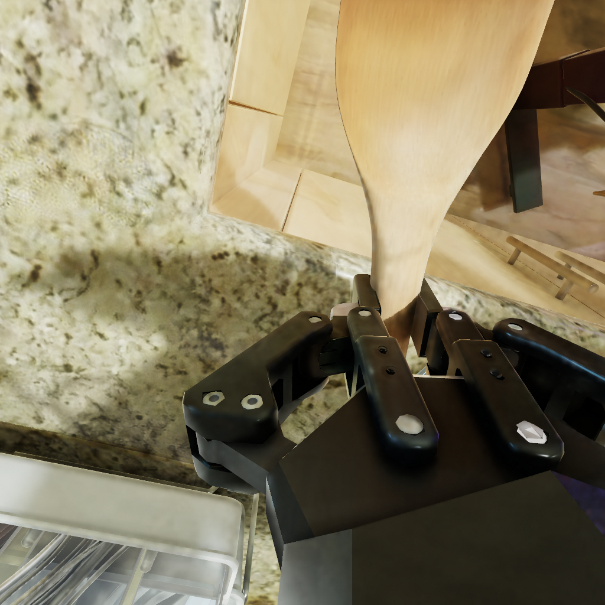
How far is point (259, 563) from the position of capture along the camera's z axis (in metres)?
0.39

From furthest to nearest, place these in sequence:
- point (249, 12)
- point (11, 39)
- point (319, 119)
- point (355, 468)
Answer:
point (319, 119), point (249, 12), point (11, 39), point (355, 468)

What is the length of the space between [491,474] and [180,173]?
20.9 centimetres

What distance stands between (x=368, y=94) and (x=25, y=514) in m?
0.30

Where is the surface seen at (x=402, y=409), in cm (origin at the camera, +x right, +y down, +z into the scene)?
(2.2, 2.4, 7.9)

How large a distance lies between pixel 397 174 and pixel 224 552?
0.24m

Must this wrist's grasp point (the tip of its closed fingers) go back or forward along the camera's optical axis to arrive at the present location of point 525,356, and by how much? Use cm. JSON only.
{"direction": "back", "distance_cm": 5.4}

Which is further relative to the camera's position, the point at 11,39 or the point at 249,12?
the point at 249,12

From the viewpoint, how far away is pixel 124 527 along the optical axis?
22.6 centimetres

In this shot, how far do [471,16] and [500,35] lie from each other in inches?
0.44

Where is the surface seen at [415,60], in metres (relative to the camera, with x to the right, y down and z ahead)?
(0.038, -0.083, 0.121)

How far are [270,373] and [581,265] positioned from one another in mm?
617

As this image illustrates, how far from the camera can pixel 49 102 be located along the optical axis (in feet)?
0.65

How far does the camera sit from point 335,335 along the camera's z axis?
0.12 meters

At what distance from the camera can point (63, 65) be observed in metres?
0.19

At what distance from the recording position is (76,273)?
242mm

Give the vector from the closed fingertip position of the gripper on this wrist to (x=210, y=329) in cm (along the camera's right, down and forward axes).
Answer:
(-10.8, 2.3, 8.5)

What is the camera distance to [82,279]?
9.60 inches

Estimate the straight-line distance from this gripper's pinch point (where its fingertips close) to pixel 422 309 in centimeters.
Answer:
3.2

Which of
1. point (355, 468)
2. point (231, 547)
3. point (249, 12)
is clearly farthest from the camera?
point (249, 12)

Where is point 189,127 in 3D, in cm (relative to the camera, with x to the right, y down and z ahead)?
(-6.3, -9.8, 20.0)

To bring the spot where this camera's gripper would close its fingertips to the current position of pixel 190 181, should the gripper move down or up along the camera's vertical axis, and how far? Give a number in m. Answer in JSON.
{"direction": "up", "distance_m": 0.069}

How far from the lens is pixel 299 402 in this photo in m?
0.12

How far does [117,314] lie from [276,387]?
0.625 feet

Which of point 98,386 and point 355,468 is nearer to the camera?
point 355,468

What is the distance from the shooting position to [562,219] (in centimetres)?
104.6
